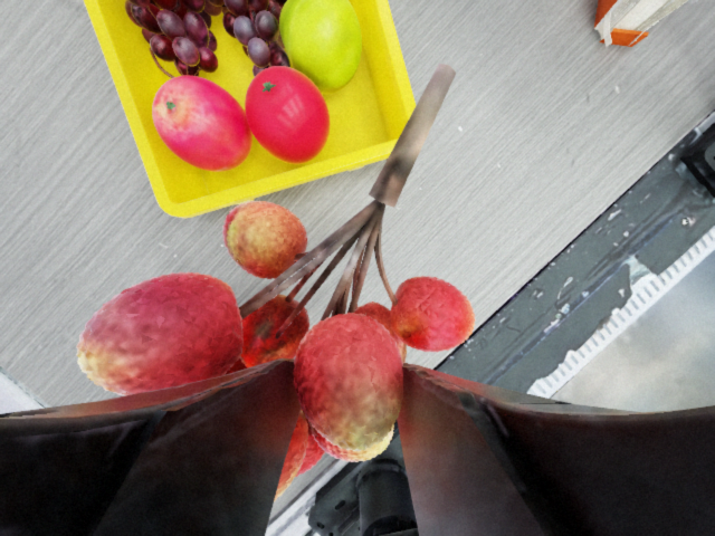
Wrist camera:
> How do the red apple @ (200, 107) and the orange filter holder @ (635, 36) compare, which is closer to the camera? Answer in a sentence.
Comparing how far the red apple @ (200, 107) and the orange filter holder @ (635, 36) are from the camera, the nearer is the red apple.
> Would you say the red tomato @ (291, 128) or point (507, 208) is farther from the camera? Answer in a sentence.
Given the red tomato @ (291, 128) and point (507, 208), the farther one from the lens is point (507, 208).
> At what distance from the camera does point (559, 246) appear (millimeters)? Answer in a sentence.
The distance from the camera to point (559, 246) is 300 millimeters.
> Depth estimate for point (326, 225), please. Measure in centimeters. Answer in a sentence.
The distance between the lens and point (326, 225) is 29.1 centimeters.
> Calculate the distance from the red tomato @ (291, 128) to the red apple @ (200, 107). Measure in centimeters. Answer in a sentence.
Going straight from the red tomato @ (291, 128) to the red apple @ (200, 107) covers 7.4 centimeters.
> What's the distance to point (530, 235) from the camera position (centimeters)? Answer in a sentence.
From the lens, point (530, 235) is about 29.8 centimeters away.
